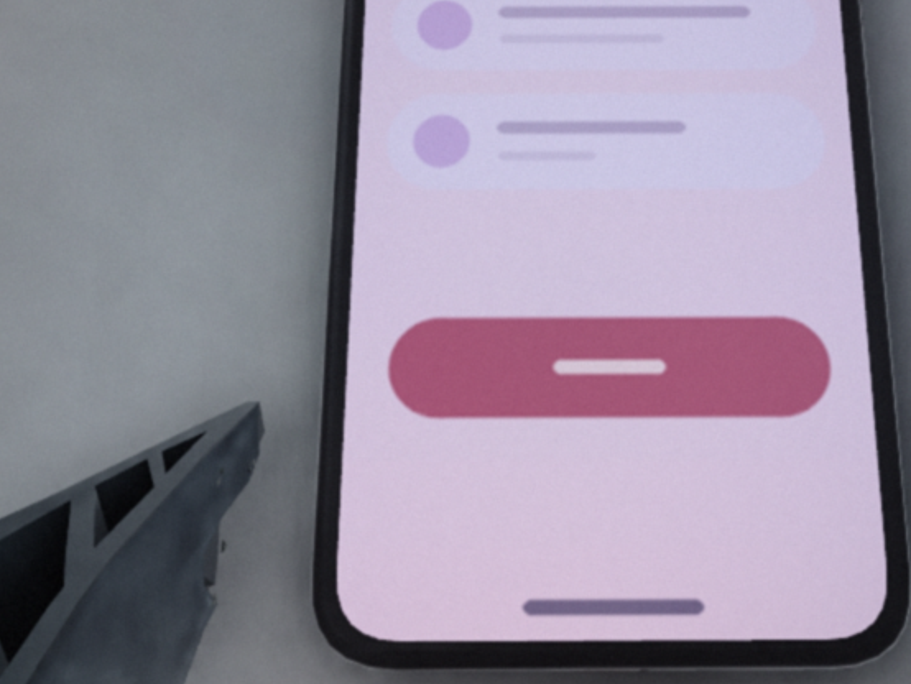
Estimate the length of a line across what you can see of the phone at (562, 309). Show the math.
Actual span ≈ 7.3 cm
Endpoints: (325, 309), (887, 309)
Apparent span = 887 − 325 = 562 px
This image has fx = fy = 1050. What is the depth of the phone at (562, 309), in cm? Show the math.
Depth = focal length × actual span ÷ apparent span = 1050 × 7.3 ÷ 562 = 13.6 cm
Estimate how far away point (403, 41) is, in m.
0.145
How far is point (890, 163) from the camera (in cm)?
15.3
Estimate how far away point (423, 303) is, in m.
0.135
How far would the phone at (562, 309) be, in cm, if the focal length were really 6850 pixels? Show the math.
Depth = focal length × actual span ÷ apparent span = 6850 × 7.3 ÷ 562 = 89.0 cm
